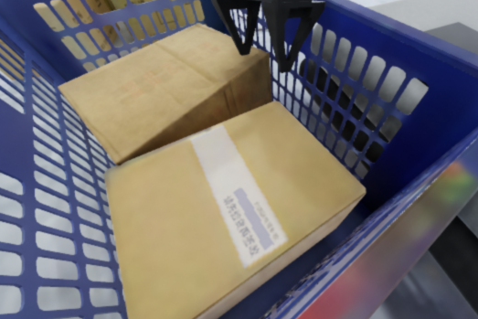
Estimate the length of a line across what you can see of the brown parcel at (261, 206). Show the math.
True size ~ 22.6 cm
Endpoints: (118, 265), (349, 171)
Apparent size = sqrt((349 - 118)**2 + (265 - 171)**2) = 249 px
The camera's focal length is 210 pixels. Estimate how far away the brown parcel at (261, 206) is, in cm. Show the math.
Distance from the camera = focal length * true size / apparent size = 210 * 22.6 / 249 = 19.1 cm
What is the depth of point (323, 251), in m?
0.305
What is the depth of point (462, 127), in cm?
17.3
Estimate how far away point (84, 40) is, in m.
0.565
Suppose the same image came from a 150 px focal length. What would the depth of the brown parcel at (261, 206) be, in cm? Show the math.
Distance from the camera = focal length * true size / apparent size = 150 * 22.6 / 249 = 13.6 cm
